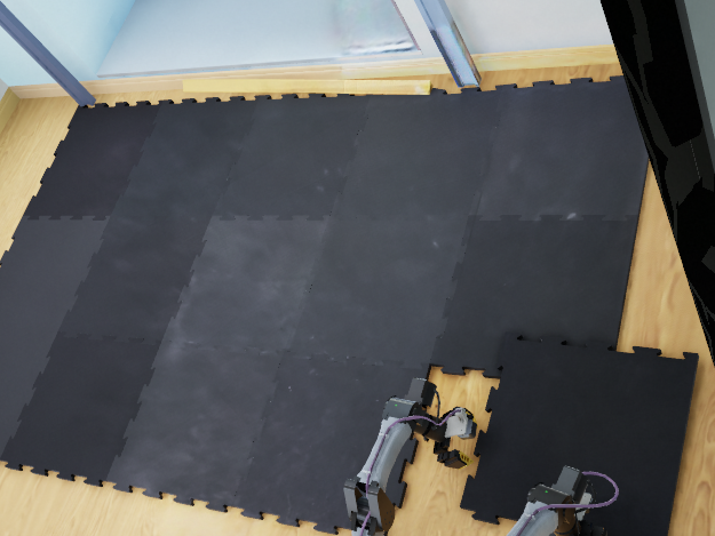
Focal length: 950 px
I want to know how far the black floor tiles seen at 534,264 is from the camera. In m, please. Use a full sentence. From the lens, the black floor tiles seen at 534,264 is about 2.61 m away.
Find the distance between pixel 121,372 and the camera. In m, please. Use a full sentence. Pixel 121,372 appears at a camera distance of 3.06 m.
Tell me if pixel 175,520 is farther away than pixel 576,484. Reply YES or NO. YES
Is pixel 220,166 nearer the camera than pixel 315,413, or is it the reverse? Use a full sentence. Weighing pixel 220,166 against pixel 315,413 for camera distance, the nearer is pixel 315,413.
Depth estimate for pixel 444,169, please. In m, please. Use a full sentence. The estimated depth of pixel 444,169 from the camera is 2.93 m.
